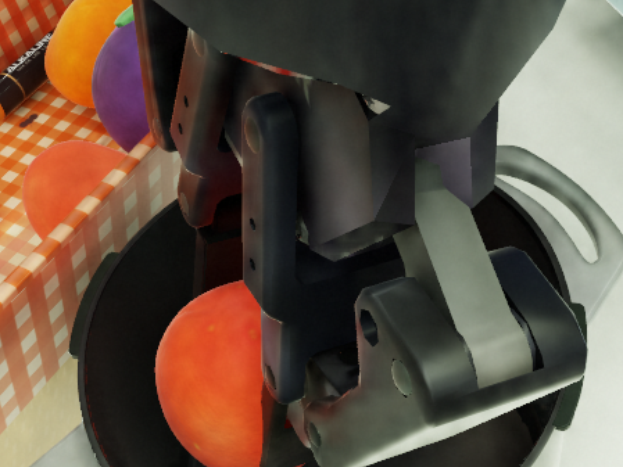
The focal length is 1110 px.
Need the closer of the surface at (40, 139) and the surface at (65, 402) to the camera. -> Going with the surface at (65, 402).
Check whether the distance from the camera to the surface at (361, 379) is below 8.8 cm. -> no
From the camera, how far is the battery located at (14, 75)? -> Somewhere near 43.7 cm.
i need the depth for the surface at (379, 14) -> Close to 14.1 cm.
